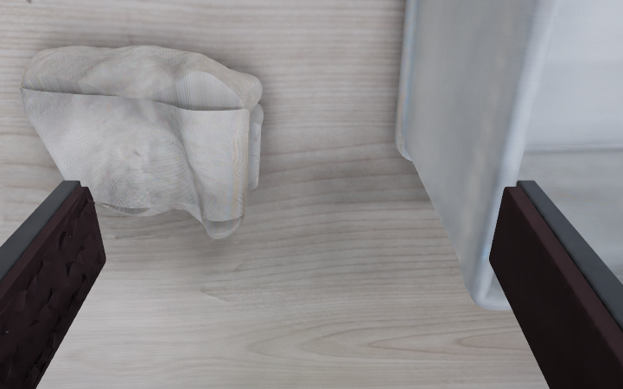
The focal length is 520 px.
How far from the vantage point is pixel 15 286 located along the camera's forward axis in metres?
0.08

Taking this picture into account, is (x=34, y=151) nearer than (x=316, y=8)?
No

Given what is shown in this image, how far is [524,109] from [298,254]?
0.16 metres

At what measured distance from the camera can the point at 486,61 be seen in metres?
0.13

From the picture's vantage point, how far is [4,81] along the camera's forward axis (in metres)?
0.21

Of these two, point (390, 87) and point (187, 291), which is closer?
point (390, 87)

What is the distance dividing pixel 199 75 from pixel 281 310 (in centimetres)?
14.3

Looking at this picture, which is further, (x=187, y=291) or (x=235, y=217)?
(x=187, y=291)

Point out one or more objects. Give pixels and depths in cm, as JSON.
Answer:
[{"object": "beige folded cloth", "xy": [177, 149], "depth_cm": 18.7}]

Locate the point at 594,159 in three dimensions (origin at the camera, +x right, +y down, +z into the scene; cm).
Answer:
(12.0, -1.5, 21.8)

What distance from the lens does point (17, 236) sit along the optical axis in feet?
0.29

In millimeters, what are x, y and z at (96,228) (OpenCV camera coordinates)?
(-45, 7, 109)

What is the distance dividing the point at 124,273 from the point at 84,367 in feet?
0.24

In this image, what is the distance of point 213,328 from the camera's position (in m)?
0.28

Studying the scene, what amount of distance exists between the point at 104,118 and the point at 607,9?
18.2cm

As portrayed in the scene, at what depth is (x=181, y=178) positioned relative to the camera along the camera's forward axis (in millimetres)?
191

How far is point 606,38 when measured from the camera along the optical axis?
0.626 feet

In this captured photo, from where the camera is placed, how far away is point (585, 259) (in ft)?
0.27
